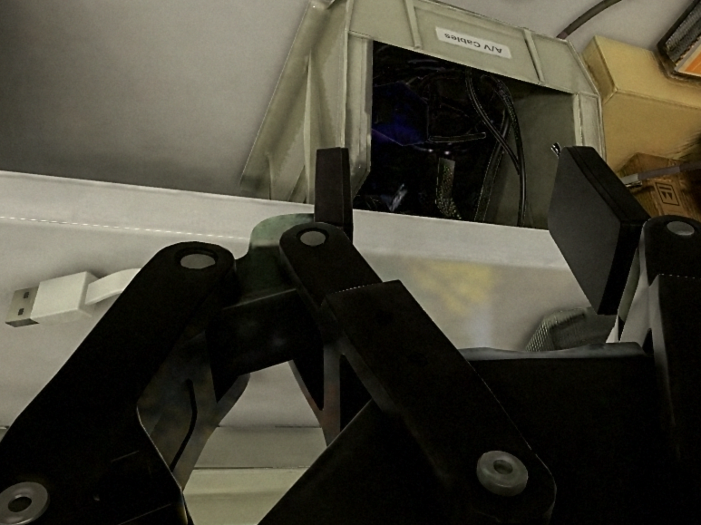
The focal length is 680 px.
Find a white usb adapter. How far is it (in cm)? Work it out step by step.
Location: (50, 310)
Edge pixels: (69, 274), (77, 319)
Size in the image = √((77 − 69)² + (319 − 274)²) = 46 px
Real size ≈ 1.5 cm
Distance = focal length × real size / size in the image = 680 × 1.5 / 46 = 22.2 cm
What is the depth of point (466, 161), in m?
0.573
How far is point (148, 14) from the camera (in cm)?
50.0
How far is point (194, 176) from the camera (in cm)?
66.2
